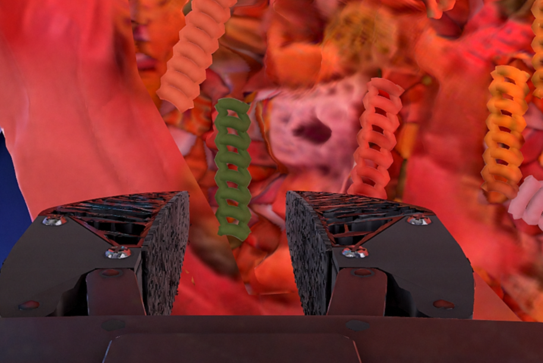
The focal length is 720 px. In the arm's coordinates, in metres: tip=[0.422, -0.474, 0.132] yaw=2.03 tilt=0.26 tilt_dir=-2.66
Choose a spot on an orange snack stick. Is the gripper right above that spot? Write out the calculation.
Orange snack stick: pixel (185, 65)
Spot straight below the gripper: (238, 203)
Offset right in the picture ≈ -0.019 m
Offset up in the picture ≈ 0.050 m
Picture right, in the arm's axes = (cos(yaw), sin(yaw)) = (cos(2.03), sin(2.03)) = (-0.443, 0.896)
Picture up, in the arm's axes = (-sin(yaw), cos(yaw)) = (-0.896, -0.443)
Move = offset right × picture right + offset up × picture up = -0.019 × (-0.443, 0.896) + 0.050 × (-0.896, -0.443) = (-0.036, -0.039) m
New position = tip + move = (0.422, -0.474) + (-0.036, -0.039) = (0.386, -0.513) m
Length of the move = √((-0.036)² + (-0.039)²) = 0.053 m
Lined up (within 0.02 m)? 0.053 ≥ 0.02, so no
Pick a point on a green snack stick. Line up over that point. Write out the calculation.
Green snack stick: pixel (229, 139)
Spot straight below the gripper: (238, 203)
Offset right in the picture ≈ -0.003 m
Offset up in the picture ≈ 0.023 m
Picture right, in the arm's axes = (cos(yaw), sin(yaw)) = (cos(2.03), sin(2.03)) = (-0.443, 0.896)
Picture up, in the arm's axes = (-sin(yaw), cos(yaw)) = (-0.896, -0.443)
Move = offset right × picture right + offset up × picture up = -0.003 × (-0.443, 0.896) + 0.023 × (-0.896, -0.443) = (-0.019, -0.013) m
New position = tip + move = (0.422, -0.474) + (-0.019, -0.013) = (0.403, -0.487) m
Length of the move = √((-0.019)² + (-0.013)²) = 0.023 m
Lined up to begin with (within 0.02 m)? 0.023 ≥ 0.02, so no
